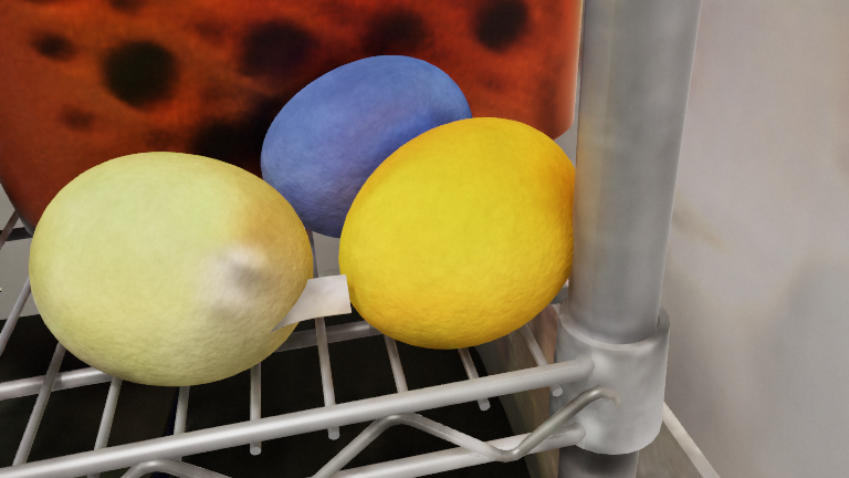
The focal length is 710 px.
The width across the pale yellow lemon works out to seven centimetres.
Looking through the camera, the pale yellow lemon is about seventeen centimetres away.
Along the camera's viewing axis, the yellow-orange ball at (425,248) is eighteen centimetres out.
